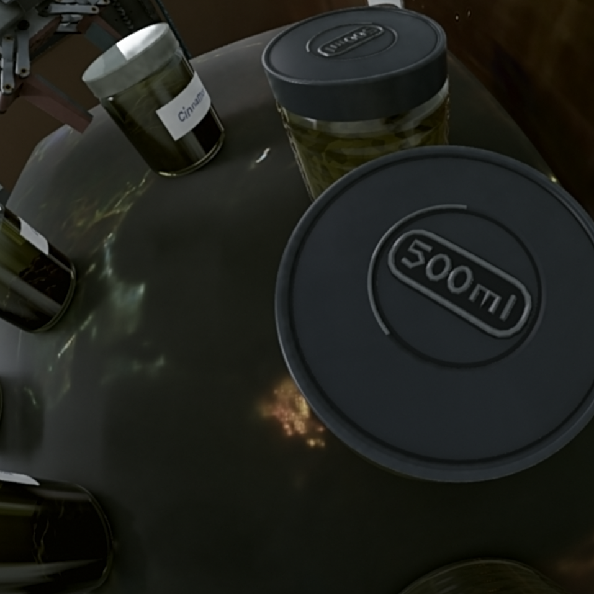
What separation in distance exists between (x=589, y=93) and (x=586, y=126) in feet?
0.133

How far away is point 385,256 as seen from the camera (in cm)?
8.6

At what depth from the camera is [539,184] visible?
0.082 m

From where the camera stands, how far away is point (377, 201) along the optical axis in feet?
0.304

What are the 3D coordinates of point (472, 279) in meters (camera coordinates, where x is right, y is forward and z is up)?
(0.040, 0.077, 0.004)

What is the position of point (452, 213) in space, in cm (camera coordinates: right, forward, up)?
(4.0, 8.6, 2.1)

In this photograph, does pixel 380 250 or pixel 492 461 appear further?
pixel 380 250

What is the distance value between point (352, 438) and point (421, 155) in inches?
3.07

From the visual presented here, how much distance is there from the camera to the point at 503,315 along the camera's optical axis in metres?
0.071

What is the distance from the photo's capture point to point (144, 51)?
0.186 meters

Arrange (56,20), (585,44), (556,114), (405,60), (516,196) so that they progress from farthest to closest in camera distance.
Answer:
(556,114)
(585,44)
(56,20)
(405,60)
(516,196)

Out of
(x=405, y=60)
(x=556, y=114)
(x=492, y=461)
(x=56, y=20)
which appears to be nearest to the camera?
(x=492, y=461)

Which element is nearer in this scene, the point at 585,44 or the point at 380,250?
the point at 380,250

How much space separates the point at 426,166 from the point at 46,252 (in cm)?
26.8

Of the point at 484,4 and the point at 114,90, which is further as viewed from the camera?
the point at 484,4

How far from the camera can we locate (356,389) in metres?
0.073

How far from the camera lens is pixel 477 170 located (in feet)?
0.292

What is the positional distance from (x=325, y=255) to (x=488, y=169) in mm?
53

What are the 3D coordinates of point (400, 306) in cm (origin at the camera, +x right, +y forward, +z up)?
(2.3, 7.9, -0.2)

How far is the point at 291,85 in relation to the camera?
5.16 inches

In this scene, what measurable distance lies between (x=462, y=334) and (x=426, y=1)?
2.671ft

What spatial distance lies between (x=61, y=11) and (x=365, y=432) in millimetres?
341

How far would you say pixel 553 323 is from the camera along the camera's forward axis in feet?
0.219
